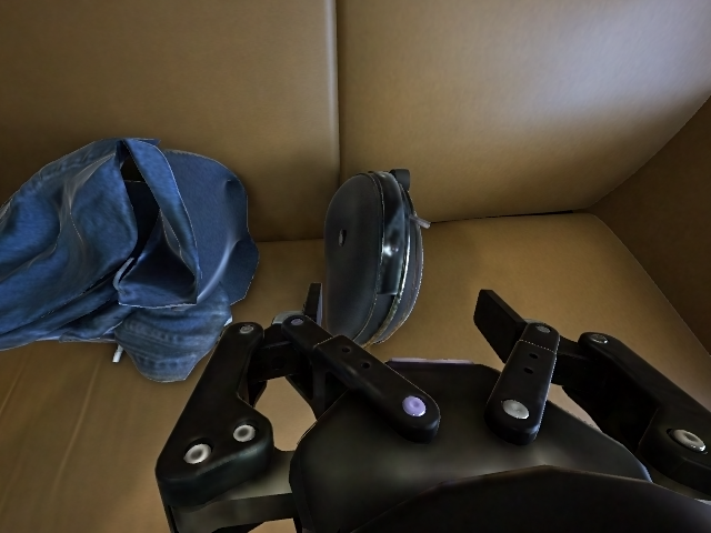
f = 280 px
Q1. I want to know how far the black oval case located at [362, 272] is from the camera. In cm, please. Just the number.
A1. 31.7

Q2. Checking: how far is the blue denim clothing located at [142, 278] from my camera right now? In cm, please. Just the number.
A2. 29.8

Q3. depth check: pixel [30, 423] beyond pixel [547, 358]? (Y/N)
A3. Y

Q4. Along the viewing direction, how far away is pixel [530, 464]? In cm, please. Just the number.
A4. 6.3

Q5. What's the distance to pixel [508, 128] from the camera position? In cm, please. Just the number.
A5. 39.7

